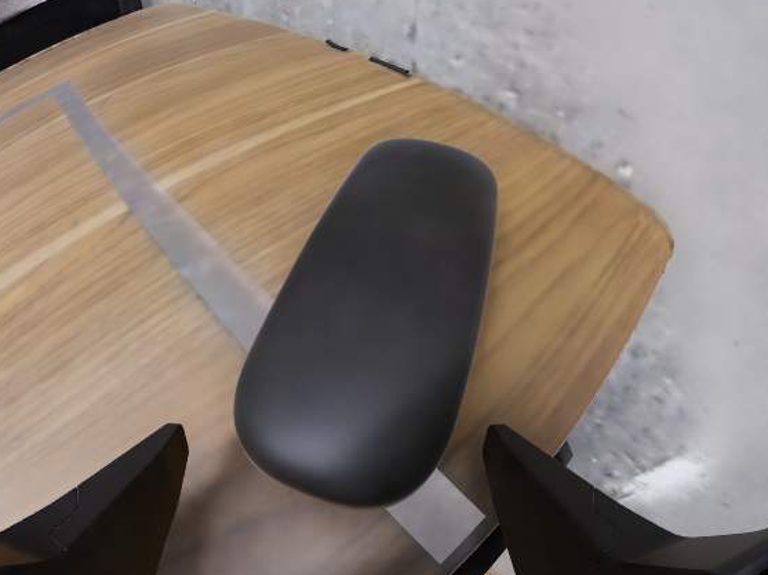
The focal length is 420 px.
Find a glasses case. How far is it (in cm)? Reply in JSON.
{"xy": [388, 385], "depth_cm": 10.4}
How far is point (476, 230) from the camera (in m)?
0.14
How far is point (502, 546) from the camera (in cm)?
13.3
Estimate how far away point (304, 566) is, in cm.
10.5
